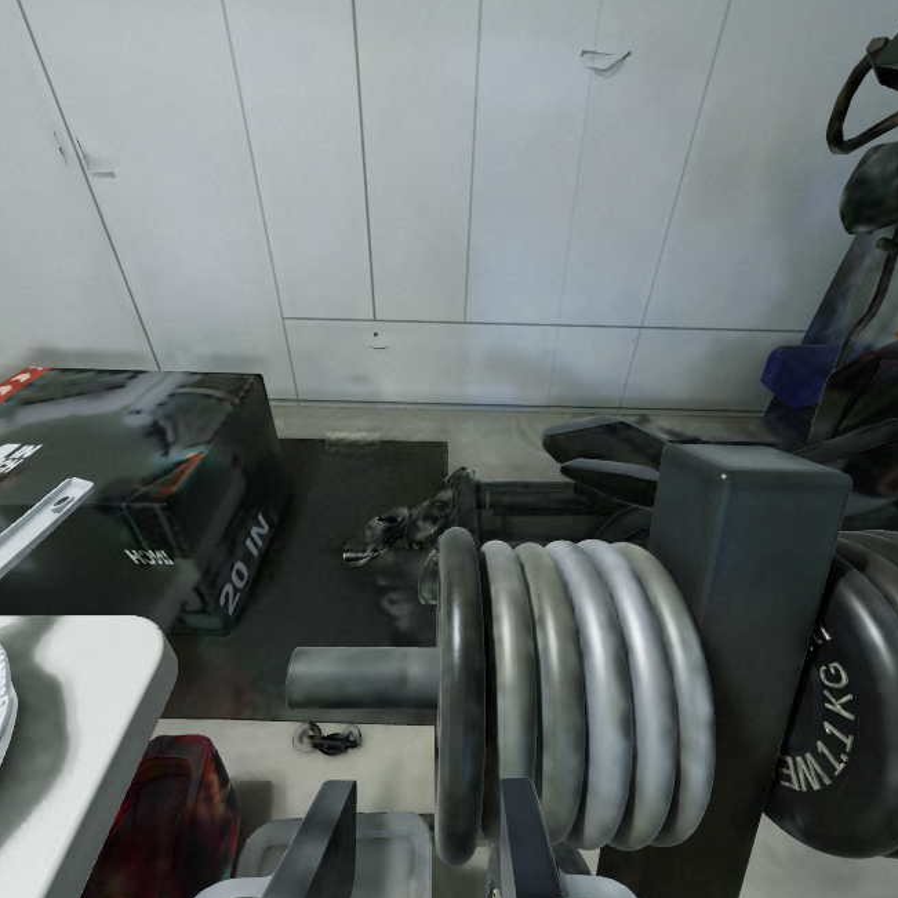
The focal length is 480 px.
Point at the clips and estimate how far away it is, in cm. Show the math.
Location: (341, 742)
Edges: (292, 736), (361, 741)
Size in pixels = √((361 − 292)² + (741 − 736)²) = 69 px
Actual size ≈ 16.4 cm
Distance = focal length × actual size / size in pixels = 480 × 16.4 / 69 = 114.1 cm
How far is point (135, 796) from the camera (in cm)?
82.6
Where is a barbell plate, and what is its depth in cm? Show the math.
Location: (464, 806)
Edges: (438, 696), (485, 696)
Size in pixels = 485 − 438 = 47 px
Actual size ≈ 1.5 cm
Distance = focal length × actual size / size in pixels = 480 × 1.5 / 47 = 15.3 cm
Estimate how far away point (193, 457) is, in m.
1.18
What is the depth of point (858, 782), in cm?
17.5
